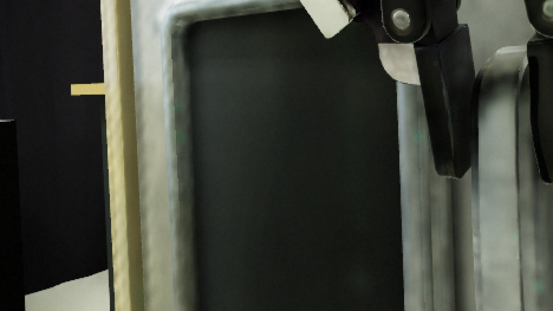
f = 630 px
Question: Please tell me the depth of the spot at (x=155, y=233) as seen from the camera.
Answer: The scene depth at the spot at (x=155, y=233) is 325 millimeters.

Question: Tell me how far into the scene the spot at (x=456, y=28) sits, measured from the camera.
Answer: The distance from the camera to the spot at (x=456, y=28) is 159 millimeters.

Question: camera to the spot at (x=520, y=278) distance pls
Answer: Seen from the camera, the spot at (x=520, y=278) lies at a depth of 154 millimeters.

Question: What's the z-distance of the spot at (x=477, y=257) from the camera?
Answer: In this image, the depth of the spot at (x=477, y=257) is roughly 164 millimeters.

